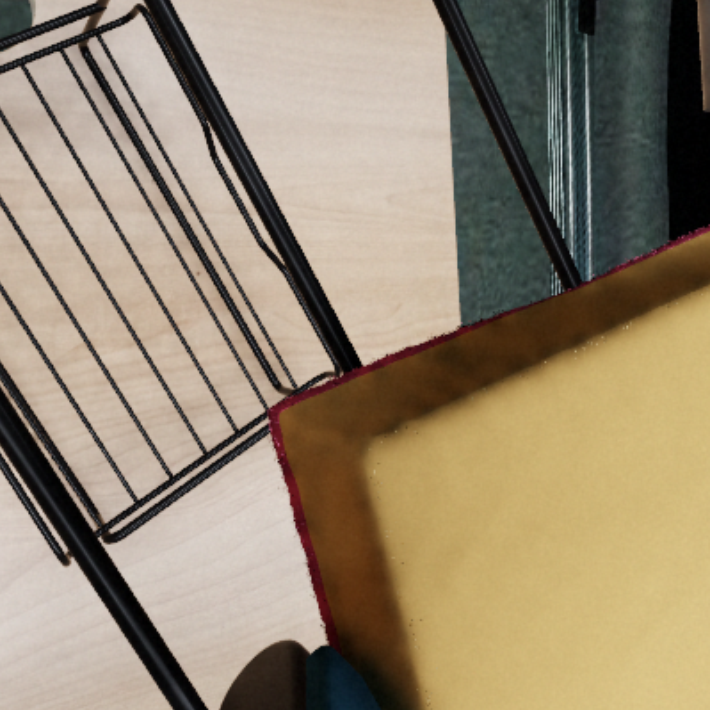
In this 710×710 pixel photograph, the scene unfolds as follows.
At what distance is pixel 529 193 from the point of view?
159 mm

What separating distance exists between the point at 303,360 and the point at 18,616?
0.17 meters

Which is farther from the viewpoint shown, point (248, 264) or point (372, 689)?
point (248, 264)

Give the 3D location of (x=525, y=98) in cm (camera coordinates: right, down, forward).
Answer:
(28.4, -42.7, 127.3)

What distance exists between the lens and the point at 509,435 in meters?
0.10

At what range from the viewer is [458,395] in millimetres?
97

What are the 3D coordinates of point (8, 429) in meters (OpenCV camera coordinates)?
(-0.051, 0.011, 0.120)

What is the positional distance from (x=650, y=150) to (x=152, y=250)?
124.9cm

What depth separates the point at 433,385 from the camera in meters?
0.10

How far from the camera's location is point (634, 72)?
54.30 inches

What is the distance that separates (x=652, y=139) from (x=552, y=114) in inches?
9.96

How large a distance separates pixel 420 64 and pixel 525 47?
92.4cm

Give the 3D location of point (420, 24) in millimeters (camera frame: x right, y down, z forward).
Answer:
(38, -193, 443)

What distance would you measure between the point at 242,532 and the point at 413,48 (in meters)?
0.28

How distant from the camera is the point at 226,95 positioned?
0.40m

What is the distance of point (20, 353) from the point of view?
0.37 m

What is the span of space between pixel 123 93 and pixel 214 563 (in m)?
0.24

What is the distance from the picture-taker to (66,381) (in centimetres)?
37.5

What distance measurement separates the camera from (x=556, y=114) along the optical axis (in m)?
1.27
